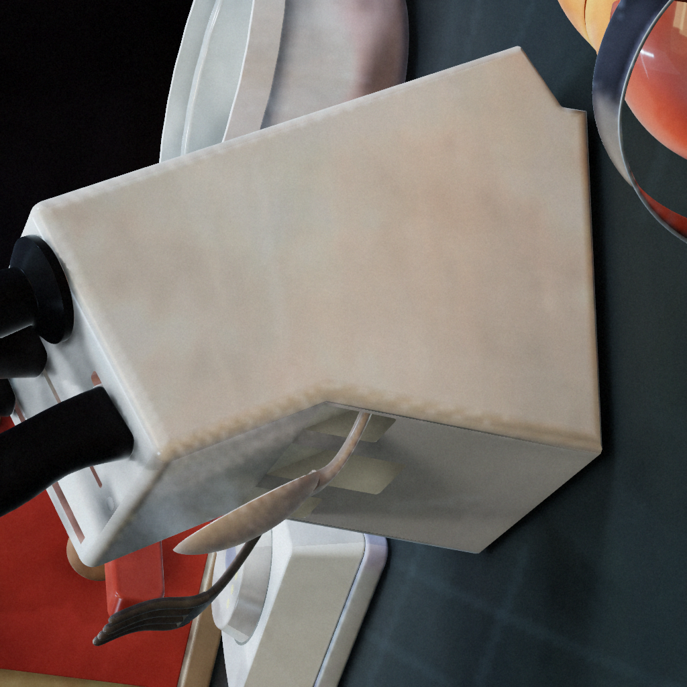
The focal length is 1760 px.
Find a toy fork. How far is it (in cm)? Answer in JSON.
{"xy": [139, 619], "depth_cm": 39.5}
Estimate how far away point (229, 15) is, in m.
0.66
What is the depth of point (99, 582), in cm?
66.8
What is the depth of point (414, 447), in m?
0.40
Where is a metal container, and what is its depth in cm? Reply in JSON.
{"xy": [628, 35], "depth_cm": 24.8}
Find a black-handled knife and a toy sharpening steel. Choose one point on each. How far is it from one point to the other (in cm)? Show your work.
Black-handled knife: at (98, 423), depth ≈ 35.9 cm
Toy sharpening steel: at (44, 289), depth ≈ 36.5 cm
Offset in the image plane ≈ 3.0 cm
Depth offset = 36.5 - 35.9 = 0.6 cm
Distance = √(offset in the image plane² + depth offset²) = √(3.0² + 0.6²) = 3.1 cm
